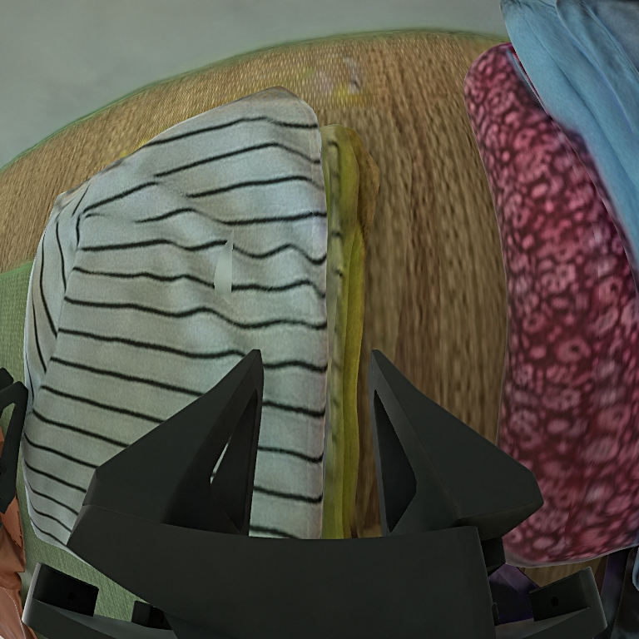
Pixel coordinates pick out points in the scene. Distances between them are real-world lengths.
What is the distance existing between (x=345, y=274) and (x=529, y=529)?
159 millimetres

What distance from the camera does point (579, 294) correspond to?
10.2cm

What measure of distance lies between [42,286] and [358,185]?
224 millimetres

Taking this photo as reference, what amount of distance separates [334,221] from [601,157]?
14.6 centimetres

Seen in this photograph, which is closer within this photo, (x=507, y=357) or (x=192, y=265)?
(x=507, y=357)

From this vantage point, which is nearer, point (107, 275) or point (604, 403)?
point (604, 403)

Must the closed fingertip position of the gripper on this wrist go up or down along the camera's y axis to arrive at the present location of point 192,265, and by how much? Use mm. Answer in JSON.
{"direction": "up", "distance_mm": 46}

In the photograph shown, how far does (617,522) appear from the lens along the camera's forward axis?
2.96 inches

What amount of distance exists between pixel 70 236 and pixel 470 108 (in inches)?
11.05

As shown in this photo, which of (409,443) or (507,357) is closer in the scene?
(409,443)

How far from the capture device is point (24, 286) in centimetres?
27.3

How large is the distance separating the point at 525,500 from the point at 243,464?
8.2 cm

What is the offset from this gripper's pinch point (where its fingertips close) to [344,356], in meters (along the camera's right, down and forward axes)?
(0.015, 0.005, 0.057)

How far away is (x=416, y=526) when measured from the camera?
61mm

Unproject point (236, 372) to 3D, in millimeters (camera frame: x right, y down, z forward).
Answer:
(-25, 16, 95)

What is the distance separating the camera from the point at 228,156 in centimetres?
16.9

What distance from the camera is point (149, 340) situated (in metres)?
0.164

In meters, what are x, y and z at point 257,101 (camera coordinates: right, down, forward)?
(-0.037, -0.131, 0.165)

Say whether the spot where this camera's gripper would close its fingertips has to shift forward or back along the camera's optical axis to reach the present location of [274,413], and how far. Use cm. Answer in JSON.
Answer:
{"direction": "forward", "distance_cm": 2.1}

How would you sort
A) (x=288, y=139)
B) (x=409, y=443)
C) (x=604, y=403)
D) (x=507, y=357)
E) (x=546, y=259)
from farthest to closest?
(x=288, y=139), (x=507, y=357), (x=546, y=259), (x=604, y=403), (x=409, y=443)

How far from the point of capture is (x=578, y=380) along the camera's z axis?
99 mm

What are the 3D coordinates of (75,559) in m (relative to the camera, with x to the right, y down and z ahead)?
(-0.251, 0.247, 0.204)

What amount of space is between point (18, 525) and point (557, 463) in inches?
20.01

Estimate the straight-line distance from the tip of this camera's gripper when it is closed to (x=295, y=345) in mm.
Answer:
32

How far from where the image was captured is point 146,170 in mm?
170

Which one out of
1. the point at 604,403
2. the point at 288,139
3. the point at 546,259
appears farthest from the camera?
the point at 288,139

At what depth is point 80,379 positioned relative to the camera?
0.157 m
